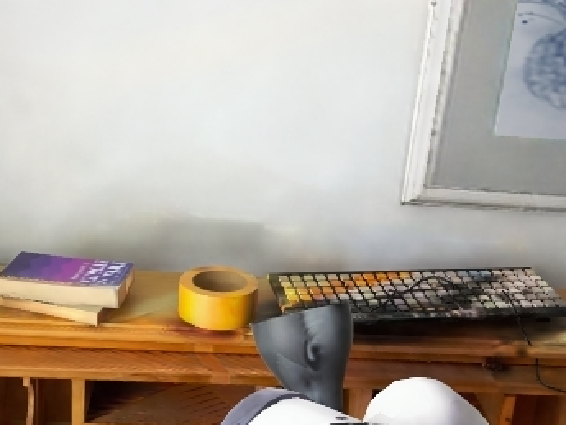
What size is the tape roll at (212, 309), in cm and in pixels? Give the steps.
Actual span: about 10.8 cm
Edges: (178, 297), (257, 297)
Span in the image = 257 - 178 = 79 px
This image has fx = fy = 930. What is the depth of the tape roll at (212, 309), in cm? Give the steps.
Depth = focal length * actual span / span in the image = 930 * 10.8 / 79 = 127.1 cm
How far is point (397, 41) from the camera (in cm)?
141.9
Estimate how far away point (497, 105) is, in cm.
144.9
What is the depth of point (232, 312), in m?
1.26
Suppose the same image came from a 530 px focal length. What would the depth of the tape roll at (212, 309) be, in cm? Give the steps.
Depth = focal length * actual span / span in the image = 530 * 10.8 / 79 = 72.5 cm
